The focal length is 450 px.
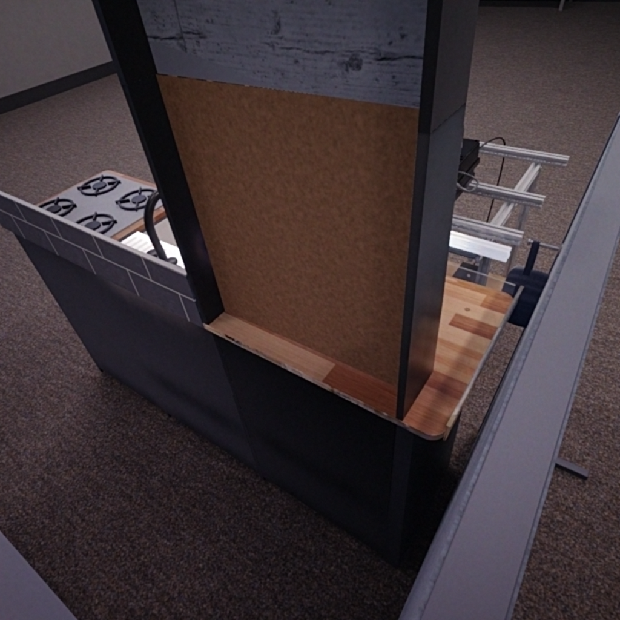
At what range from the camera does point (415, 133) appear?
1.177 ft

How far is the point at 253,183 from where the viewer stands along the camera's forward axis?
19.78 inches

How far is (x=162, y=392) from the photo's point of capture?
110.8 centimetres

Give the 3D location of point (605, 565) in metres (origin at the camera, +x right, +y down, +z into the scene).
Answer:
(0.578, 0.500, 0.874)

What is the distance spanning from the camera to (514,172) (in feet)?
6.737

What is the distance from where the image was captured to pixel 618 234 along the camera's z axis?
38.0cm

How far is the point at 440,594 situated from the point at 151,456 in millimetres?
1076

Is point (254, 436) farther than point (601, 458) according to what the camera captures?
No

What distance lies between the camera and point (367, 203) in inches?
16.88

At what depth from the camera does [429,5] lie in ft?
0.858

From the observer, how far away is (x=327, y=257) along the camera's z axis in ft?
1.665

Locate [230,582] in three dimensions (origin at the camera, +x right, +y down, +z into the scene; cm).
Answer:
(-16.1, 55.3, 90.9)

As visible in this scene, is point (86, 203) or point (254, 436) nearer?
point (254, 436)

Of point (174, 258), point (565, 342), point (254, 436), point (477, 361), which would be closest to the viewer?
point (565, 342)

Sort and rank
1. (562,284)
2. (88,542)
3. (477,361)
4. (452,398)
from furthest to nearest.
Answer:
(88,542), (477,361), (452,398), (562,284)

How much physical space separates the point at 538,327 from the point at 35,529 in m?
1.171

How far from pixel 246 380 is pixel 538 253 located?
1.288 meters

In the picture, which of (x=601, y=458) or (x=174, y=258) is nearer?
(x=174, y=258)

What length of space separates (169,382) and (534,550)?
0.848 m

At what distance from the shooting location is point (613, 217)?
15.64 inches

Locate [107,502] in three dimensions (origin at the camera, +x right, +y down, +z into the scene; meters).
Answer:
(-0.478, 0.454, 1.057)

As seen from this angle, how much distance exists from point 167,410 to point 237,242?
29.72 inches

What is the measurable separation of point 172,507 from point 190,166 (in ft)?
2.676
